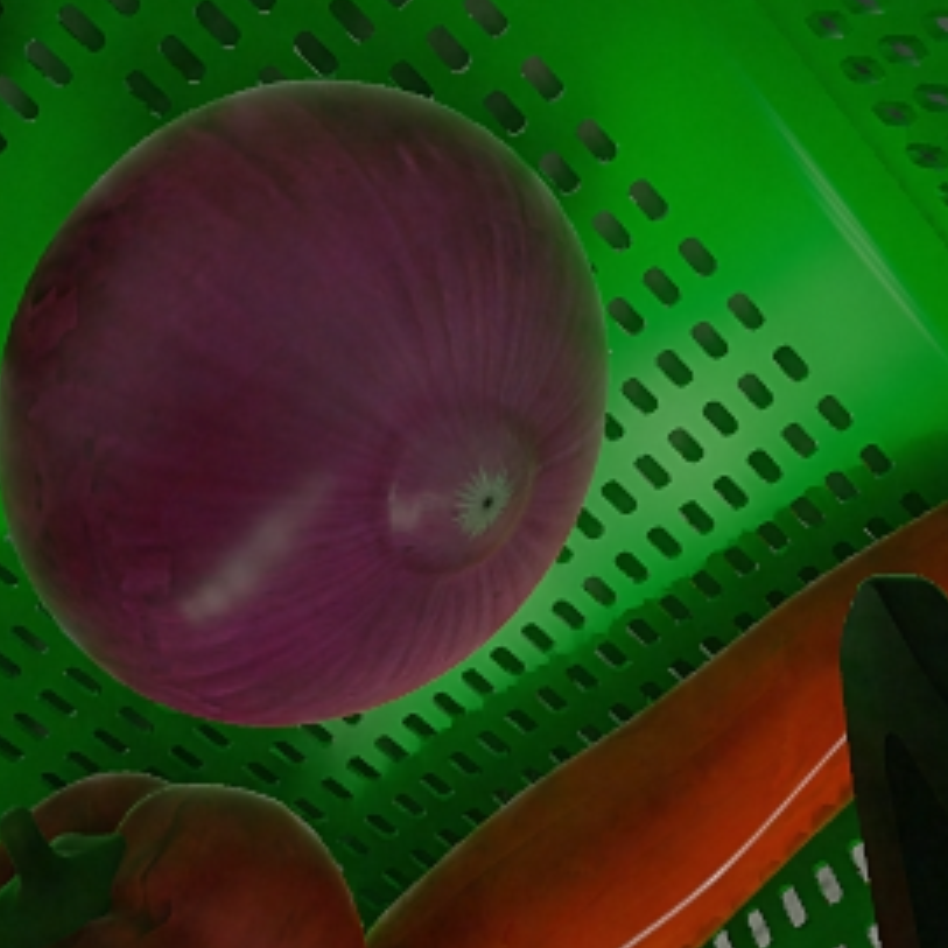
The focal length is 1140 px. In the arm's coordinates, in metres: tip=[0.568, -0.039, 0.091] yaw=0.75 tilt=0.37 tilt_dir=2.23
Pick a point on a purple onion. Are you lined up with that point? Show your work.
Purple onion: at (344, 460)
Spot straight below the gripper: (395, 596)
Gap right in the picture ~ -0.006 m
Gap up in the picture ~ 0.017 m
Picture right, in the arm's axes = (cos(yaw), sin(yaw)) = (cos(0.75), sin(0.75)) = (0.732, 0.682)
Picture up, in the arm's axes = (-sin(yaw), cos(yaw)) = (-0.682, 0.732)
Move = gap right * picture right + gap up * picture up = -0.006 * (0.732, 0.682) + 0.017 * (-0.682, 0.732) = (-0.016, 0.008) m
Goal = tip + move = (0.568, -0.039) + (-0.016, 0.008) = (0.552, -0.031) m
Length of the move = sqrt((-0.016)**2 + 0.008**2) = 0.018 m
Lined up (within 0.02 m)? 0.018 < 0.02, so yes
